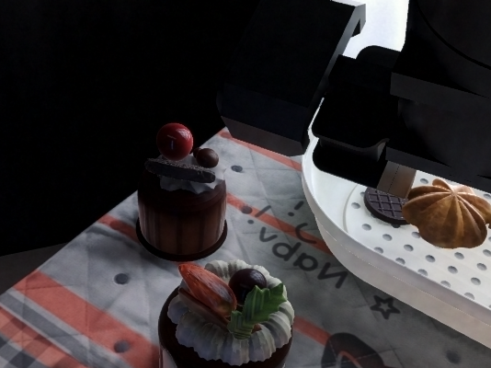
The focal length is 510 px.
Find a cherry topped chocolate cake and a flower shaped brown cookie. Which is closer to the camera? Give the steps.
Cherry topped chocolate cake: at (184, 217), depth ~ 30.3 cm
Flower shaped brown cookie: at (468, 219), depth ~ 23.8 cm
Comparison: 23.8 < 30.3
Closer to the camera: flower shaped brown cookie
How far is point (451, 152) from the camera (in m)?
0.147
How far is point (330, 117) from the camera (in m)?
0.187
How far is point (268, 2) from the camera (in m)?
0.192
